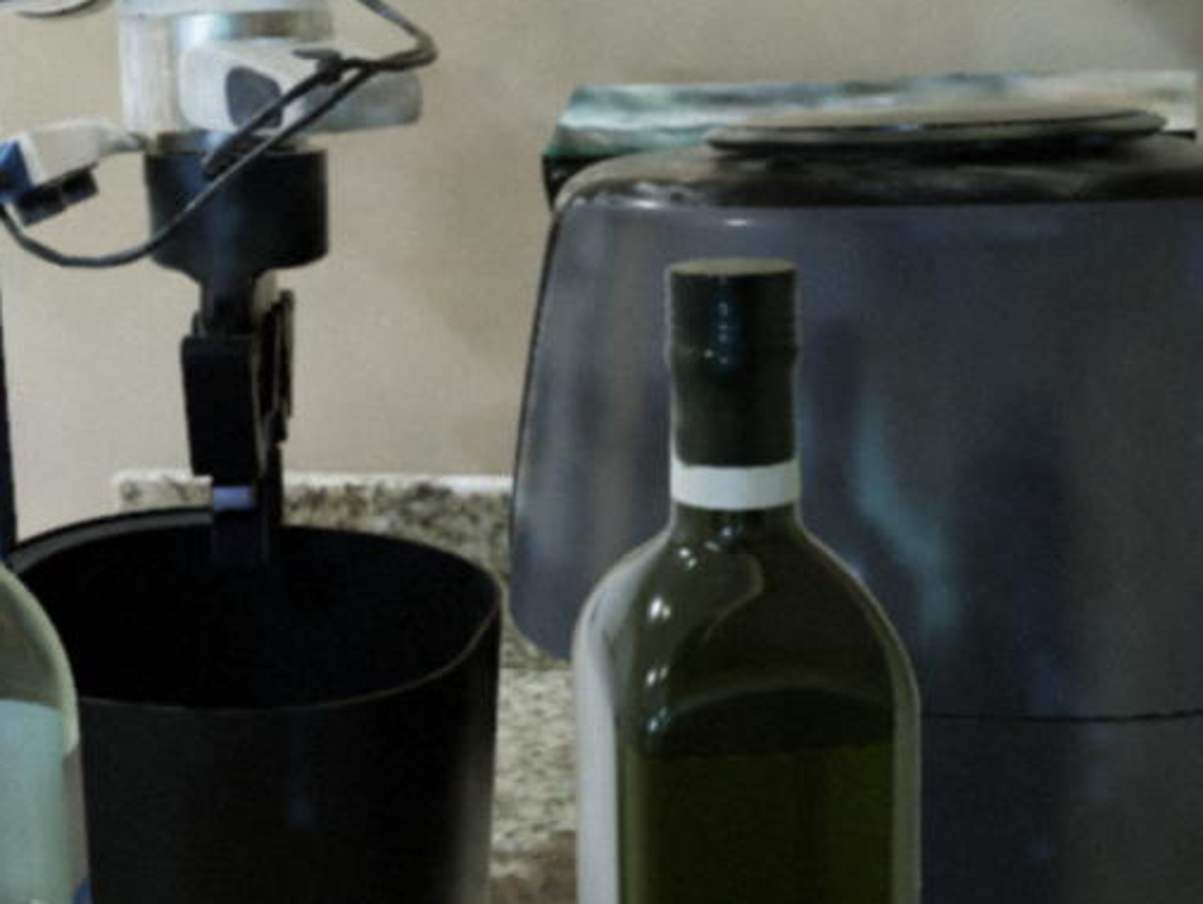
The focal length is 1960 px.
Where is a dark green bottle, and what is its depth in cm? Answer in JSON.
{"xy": [726, 643], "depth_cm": 44.5}
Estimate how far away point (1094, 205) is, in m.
0.543
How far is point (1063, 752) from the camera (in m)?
0.539
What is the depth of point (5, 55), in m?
1.133
